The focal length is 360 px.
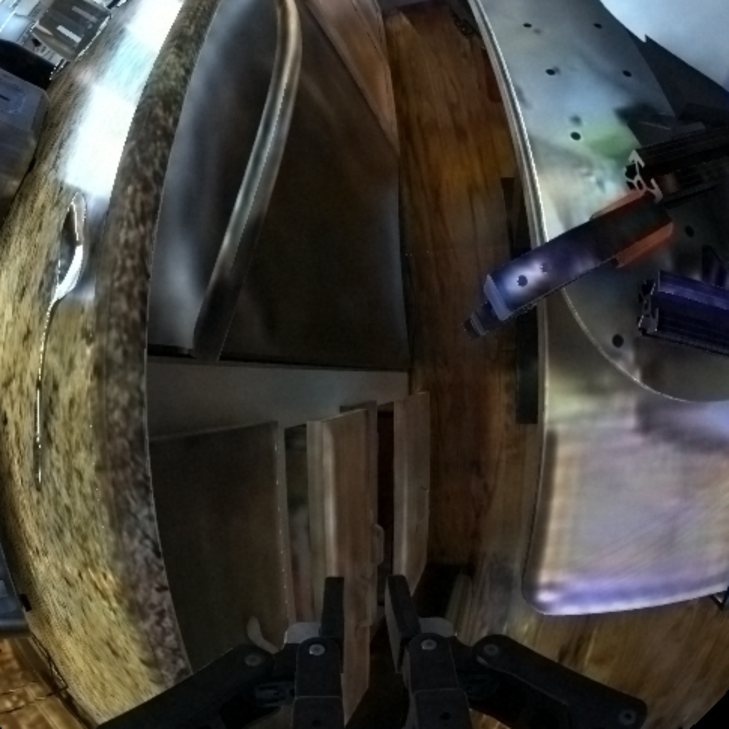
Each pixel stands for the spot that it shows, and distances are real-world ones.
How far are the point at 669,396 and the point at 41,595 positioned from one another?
1.589ft

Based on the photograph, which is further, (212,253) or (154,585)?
(212,253)

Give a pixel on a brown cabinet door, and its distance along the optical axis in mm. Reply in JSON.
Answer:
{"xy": [376, 87], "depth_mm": 745}

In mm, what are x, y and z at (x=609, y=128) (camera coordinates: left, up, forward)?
(-127, 116, 121)

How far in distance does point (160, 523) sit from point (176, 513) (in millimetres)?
15

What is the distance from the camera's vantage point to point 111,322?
0.130m

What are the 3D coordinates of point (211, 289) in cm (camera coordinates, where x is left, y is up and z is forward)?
(10.5, 5.1, 22.5)

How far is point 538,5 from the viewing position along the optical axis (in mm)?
126

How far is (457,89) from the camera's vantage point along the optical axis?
3.135 feet

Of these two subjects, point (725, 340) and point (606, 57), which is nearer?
point (725, 340)

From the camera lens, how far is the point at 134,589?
12.5cm

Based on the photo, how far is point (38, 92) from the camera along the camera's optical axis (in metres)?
0.197

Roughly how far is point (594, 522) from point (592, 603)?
0.049 meters

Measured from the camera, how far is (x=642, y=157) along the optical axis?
98mm

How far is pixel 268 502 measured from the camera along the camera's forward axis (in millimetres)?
290

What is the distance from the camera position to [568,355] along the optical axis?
0.139 m

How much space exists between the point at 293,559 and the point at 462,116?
128.3 cm

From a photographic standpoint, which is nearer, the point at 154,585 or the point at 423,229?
the point at 154,585
